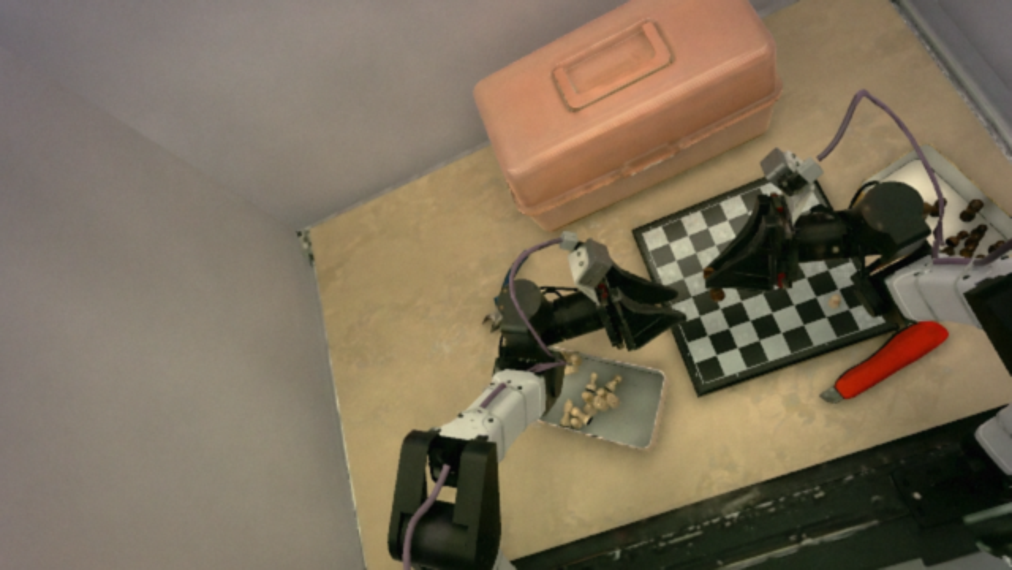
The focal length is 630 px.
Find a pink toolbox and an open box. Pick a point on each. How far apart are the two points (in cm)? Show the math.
Pink toolbox: pixel (687, 59), depth: about 86.0 cm
Open box: pixel (639, 426), depth: about 93.6 cm
Gap across the image: about 52.0 cm
Depth gap = 93.6 - 86.0 = 7.6 cm
Distance = sqrt(gap across the image^2 + depth gap^2) = sqrt(52.0^2 + 7.6^2) = 52.6 cm
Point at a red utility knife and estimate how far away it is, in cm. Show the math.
Position in the image: (900, 355)
Edges: (820, 398), (942, 324)
Size in the image = sqrt((942 - 820)^2 + (398 - 324)^2) = 143 px
True size: about 18.3 cm
Depth = focal length * true size / size in the image = 630 * 18.3 / 143 = 80.6 cm
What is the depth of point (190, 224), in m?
0.984
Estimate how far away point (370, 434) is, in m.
1.082
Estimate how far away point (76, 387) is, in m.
0.694
